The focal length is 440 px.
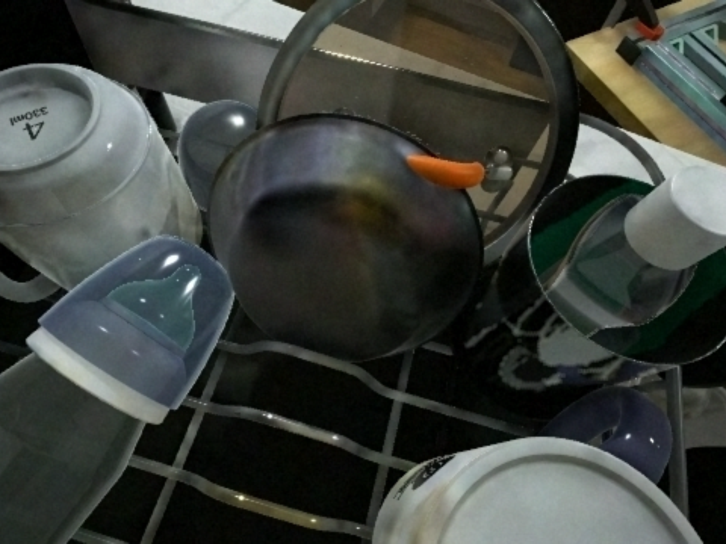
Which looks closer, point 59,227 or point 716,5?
point 59,227

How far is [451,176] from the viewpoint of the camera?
173 mm

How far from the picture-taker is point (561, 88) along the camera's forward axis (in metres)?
0.199

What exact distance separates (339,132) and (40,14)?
0.536 feet

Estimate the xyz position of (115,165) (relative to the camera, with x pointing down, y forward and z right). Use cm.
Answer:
(-4.1, 16.8, -9.5)

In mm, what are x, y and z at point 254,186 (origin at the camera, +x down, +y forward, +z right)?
(-34, 176, -43)

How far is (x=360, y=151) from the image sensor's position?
169mm

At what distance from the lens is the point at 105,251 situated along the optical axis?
0.186 meters

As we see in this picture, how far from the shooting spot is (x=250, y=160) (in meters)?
0.181

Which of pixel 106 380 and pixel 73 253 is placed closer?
pixel 106 380

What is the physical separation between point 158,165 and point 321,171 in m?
0.076

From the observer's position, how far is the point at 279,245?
0.578 ft

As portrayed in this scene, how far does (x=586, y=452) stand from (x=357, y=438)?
0.160m

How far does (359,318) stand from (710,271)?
0.127 metres

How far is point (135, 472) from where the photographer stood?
0.245 meters

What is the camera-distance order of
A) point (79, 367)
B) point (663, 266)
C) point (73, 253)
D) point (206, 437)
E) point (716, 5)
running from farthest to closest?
point (716, 5) > point (206, 437) > point (73, 253) > point (79, 367) > point (663, 266)

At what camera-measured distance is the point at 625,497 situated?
12.1 cm
